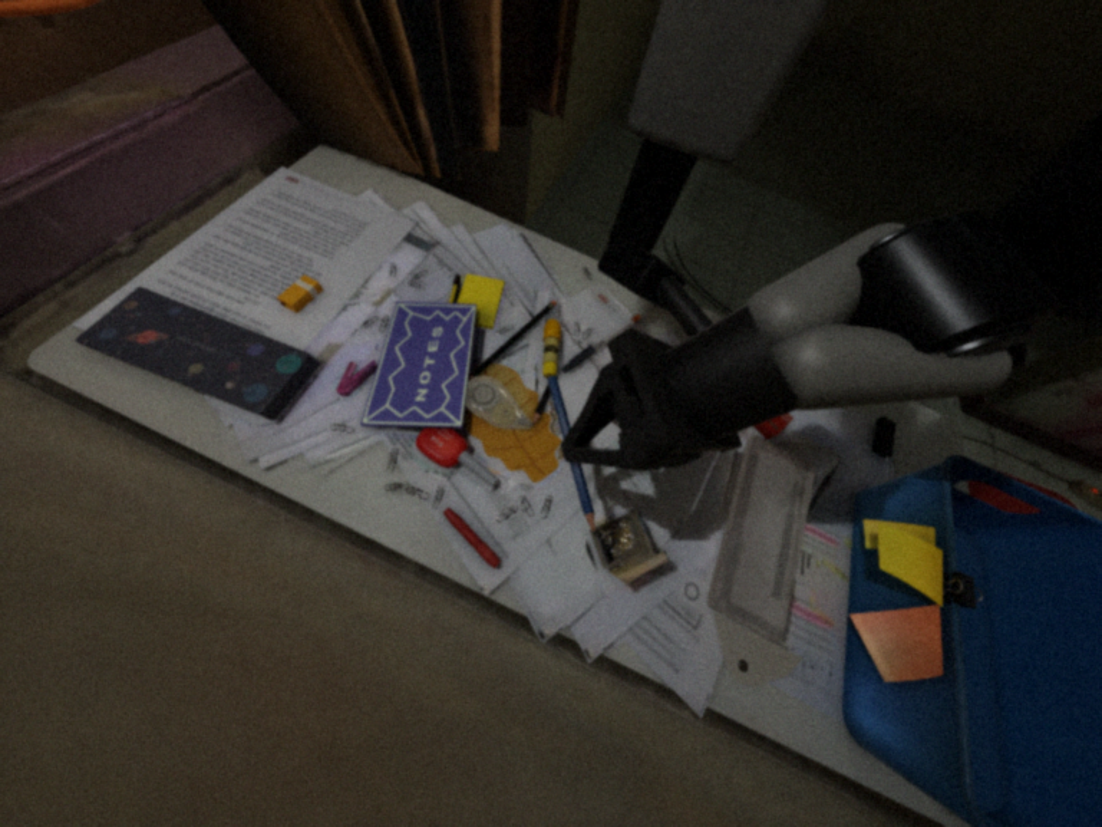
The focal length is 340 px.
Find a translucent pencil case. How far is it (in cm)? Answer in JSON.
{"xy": [775, 536], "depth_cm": 33.6}
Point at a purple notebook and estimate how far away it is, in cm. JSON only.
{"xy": [415, 355], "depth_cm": 36.5}
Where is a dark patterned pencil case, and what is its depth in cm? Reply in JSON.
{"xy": [223, 361], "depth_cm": 32.2}
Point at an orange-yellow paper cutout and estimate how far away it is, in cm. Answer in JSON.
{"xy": [523, 452], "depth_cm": 34.9}
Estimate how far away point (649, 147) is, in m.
0.586
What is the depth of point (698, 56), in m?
0.397
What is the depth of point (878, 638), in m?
0.285
